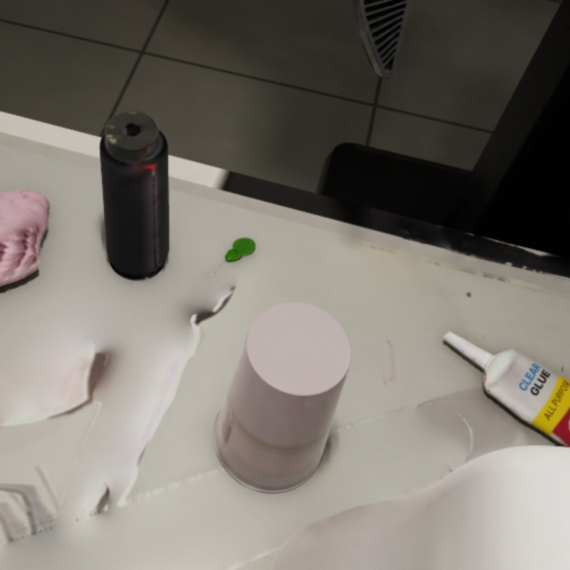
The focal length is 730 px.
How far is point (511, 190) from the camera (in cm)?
92.0
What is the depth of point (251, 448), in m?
0.416
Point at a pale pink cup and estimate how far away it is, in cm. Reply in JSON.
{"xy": [259, 441], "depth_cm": 40.5}
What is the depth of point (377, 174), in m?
1.314
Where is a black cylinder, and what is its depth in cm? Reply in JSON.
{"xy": [127, 215], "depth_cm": 46.9}
